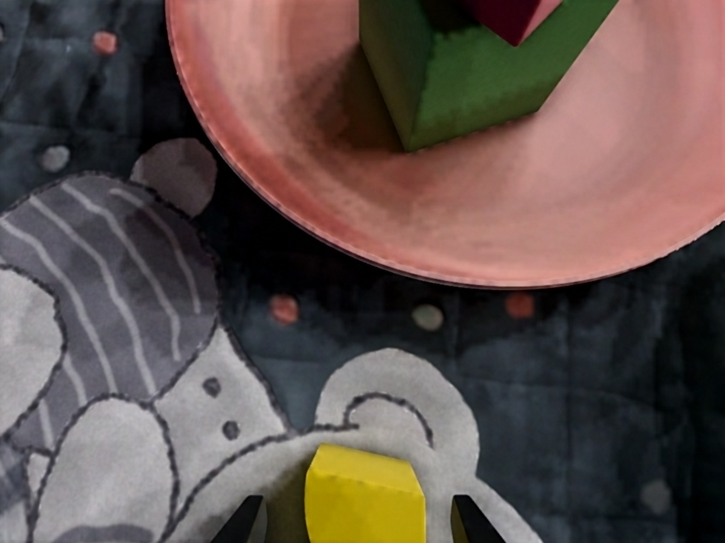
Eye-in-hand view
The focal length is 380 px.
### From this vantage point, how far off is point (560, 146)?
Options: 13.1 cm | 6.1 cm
13.1 cm

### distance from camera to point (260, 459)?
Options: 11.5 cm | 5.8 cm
11.5 cm

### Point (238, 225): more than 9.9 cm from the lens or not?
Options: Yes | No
Yes

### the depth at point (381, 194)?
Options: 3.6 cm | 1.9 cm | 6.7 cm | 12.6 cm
12.6 cm

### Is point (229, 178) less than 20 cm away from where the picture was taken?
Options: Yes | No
Yes

